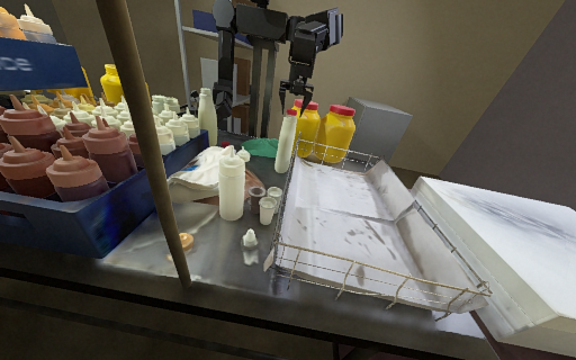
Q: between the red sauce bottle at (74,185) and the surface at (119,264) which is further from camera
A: The surface at (119,264)
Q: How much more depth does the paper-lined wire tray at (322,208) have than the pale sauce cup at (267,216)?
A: 94 millimetres
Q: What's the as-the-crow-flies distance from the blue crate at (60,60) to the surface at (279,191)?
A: 763 millimetres
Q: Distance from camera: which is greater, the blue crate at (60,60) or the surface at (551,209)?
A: The surface at (551,209)
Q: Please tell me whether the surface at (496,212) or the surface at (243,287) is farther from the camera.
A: The surface at (496,212)
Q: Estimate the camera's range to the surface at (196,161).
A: 515 millimetres
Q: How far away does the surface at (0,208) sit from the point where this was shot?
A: 271 millimetres
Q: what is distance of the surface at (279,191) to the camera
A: 491 millimetres
